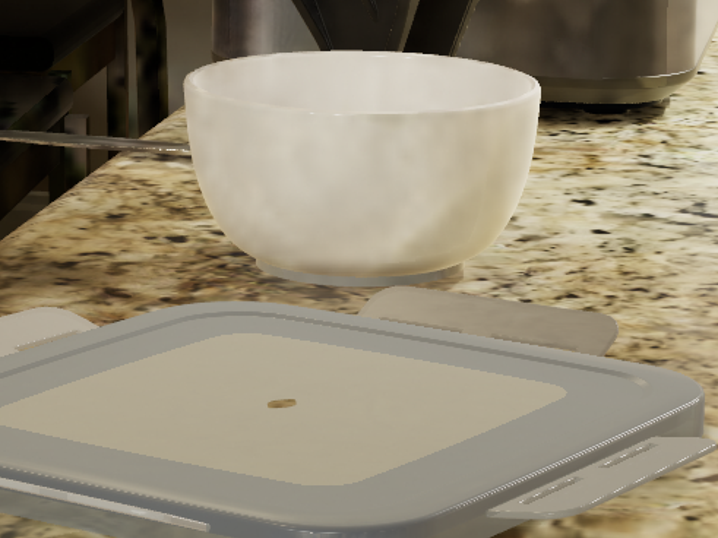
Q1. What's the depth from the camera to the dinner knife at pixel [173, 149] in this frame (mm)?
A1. 1259

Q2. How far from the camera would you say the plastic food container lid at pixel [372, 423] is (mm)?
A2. 888

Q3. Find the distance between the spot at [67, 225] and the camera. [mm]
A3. 1155

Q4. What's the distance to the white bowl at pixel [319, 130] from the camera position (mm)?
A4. 1042

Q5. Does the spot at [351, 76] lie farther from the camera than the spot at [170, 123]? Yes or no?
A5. no

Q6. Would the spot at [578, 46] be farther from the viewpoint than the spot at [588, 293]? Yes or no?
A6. yes

